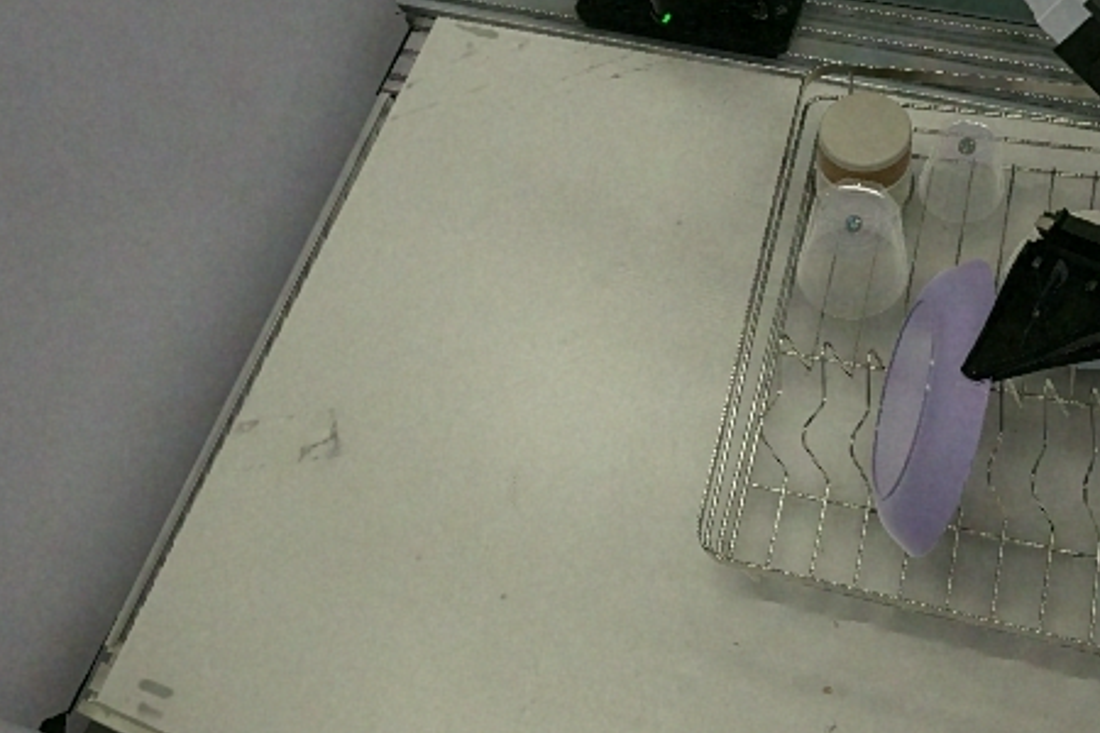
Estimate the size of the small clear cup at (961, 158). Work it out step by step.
True span ≈ 8.5 cm
Edge pixels: (961, 112), (961, 222)
Span in the image = 222 - 112 = 110 px
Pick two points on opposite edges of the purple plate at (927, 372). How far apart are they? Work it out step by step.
True span ≈ 18.1 cm
Edge pixels: (902, 544), (964, 261)
Span in the image = sqrt((964 - 902)^2 + (544 - 261)^2) = 290 px
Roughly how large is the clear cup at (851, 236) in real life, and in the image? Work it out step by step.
True span ≈ 10.9 cm
Edge pixels: (851, 178), (851, 320)
Span in the image = 320 - 178 = 142 px
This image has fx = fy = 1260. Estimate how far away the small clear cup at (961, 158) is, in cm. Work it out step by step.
Distance = focal length * true span / span in the image = 1260 * 8.5 / 110 = 97.4 cm
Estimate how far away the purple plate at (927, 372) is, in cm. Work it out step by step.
Distance = focal length * true span / span in the image = 1260 * 18.1 / 290 = 78.6 cm
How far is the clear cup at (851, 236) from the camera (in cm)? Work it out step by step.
Distance = focal length * true span / span in the image = 1260 * 10.9 / 142 = 96.7 cm
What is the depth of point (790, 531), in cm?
91.1
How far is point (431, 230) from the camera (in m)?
1.11
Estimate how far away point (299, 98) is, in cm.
113.2
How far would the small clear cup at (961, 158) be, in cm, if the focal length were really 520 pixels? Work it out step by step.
Distance = focal length * true span / span in the image = 520 * 8.5 / 110 = 40.2 cm
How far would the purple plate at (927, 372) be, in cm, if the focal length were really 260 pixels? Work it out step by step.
Distance = focal length * true span / span in the image = 260 * 18.1 / 290 = 16.2 cm
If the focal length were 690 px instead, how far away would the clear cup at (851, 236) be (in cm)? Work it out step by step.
Distance = focal length * true span / span in the image = 690 * 10.9 / 142 = 53.0 cm
